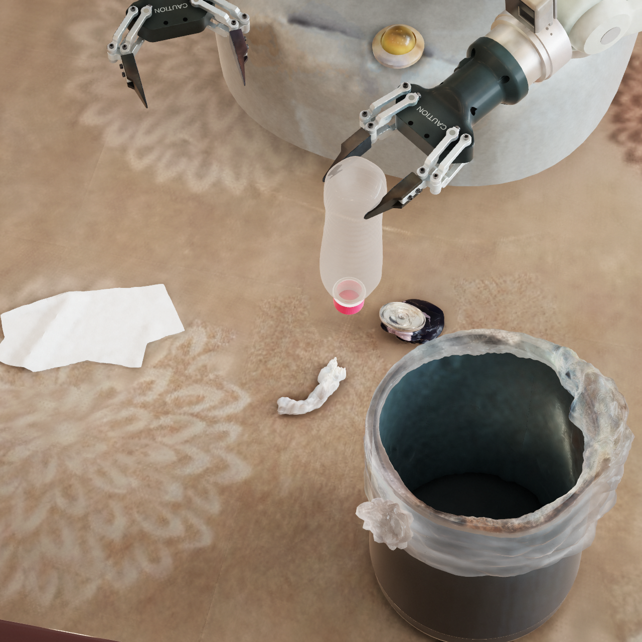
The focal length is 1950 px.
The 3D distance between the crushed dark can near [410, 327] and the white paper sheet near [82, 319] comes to 0.40 meters.
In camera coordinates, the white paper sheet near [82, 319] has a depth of 2.34 meters.
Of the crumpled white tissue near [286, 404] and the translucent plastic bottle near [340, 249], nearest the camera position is the translucent plastic bottle.
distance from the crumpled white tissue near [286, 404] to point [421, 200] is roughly 0.35 meters
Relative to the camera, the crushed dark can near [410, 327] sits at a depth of 2.28 meters.
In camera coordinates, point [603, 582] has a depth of 2.14 meters.
